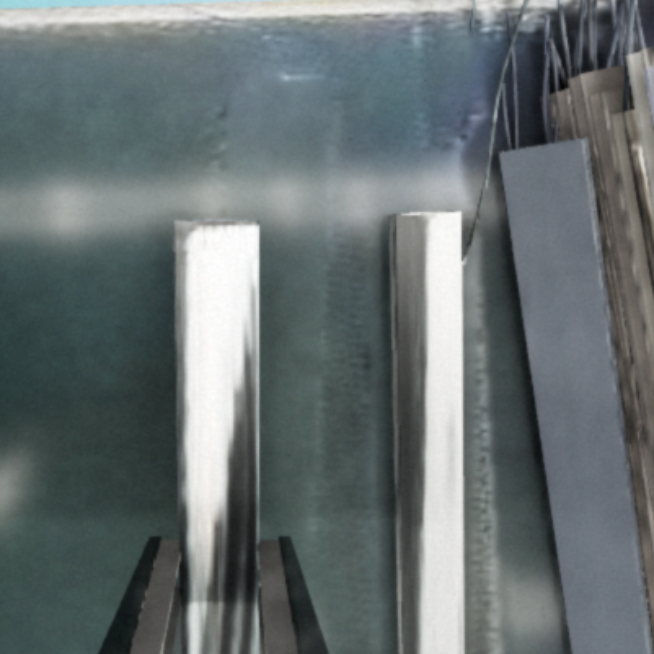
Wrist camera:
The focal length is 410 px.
which farther the spot at 459,291 vs the spot at 581,560: spot at 581,560
distance between the spot at 403,645 and the shiny bar at pixel 436,416 (millimetres): 105
measured depth of the spot at 403,645 (millimetres): 233
